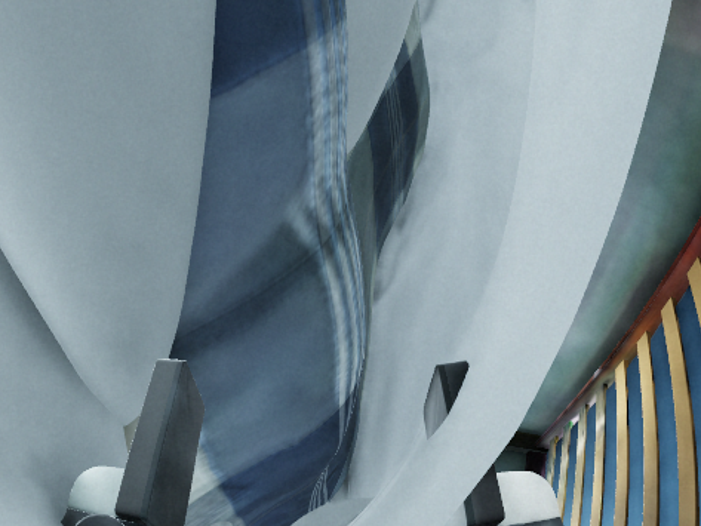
What depth would a depth sensor at the camera report for point (245, 463) (cm)? Round it. Leave out the unit.
Answer: 17
Does point (609, 408) appear deeper in the image than point (92, 436)? Return a boolean.
Answer: true
If I'm looking through this camera, how far away is point (286, 354) (cm)? Round it. Leave out the unit.
Answer: 16
Give me the range from the camera to point (301, 168). I need it in cm. Round it. Leave out the unit.
Answer: 15
How far is point (317, 110) from me, looking through this camera (cm)? Round it. Leave out the unit.
Answer: 14
depth from camera for point (169, 294)
I need it in cm. Round it. Leave out the unit.
Answer: 11
